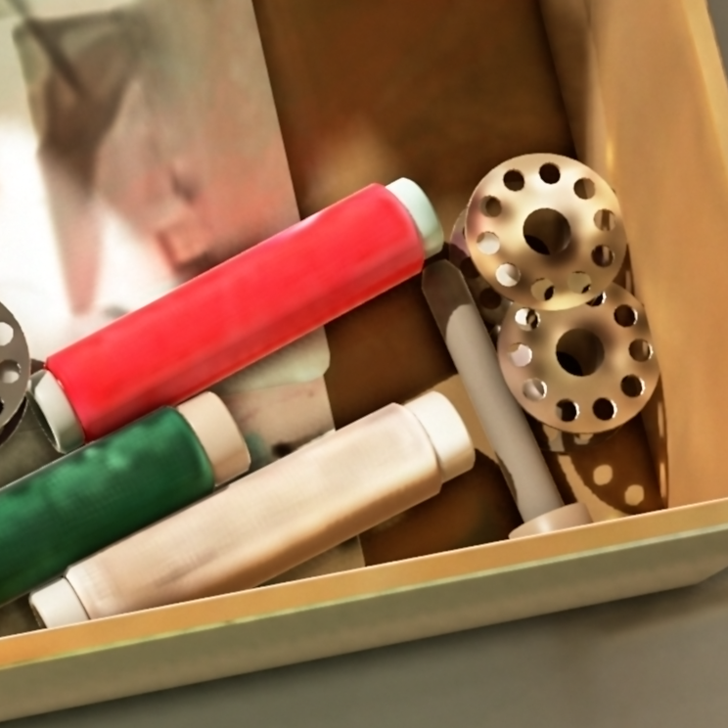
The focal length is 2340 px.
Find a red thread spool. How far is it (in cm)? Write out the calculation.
Position in the image: (352, 269)
Opposite edges: (37, 419), (434, 209)
Span in pixels = √((434 − 37)² + (419 − 209)²) = 449 px
Actual span ≈ 5.6 cm
Depth = focal length × actual span ÷ span in pixels = 2340 × 5.6 ÷ 449 = 29.2 cm
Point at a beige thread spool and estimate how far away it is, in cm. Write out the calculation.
Position in the image: (316, 503)
Opposite edges: (231, 484), (277, 575)
Span in pixels = √((277 − 231)² + (575 − 484)²) = 102 px
Actual span ≈ 1.2 cm
Depth = focal length × actual span ÷ span in pixels = 2340 × 1.2 ÷ 102 = 27.5 cm
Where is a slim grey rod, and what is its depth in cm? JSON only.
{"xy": [483, 361], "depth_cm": 29.5}
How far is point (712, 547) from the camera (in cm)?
26.5
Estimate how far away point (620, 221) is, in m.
0.295
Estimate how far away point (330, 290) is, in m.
0.287
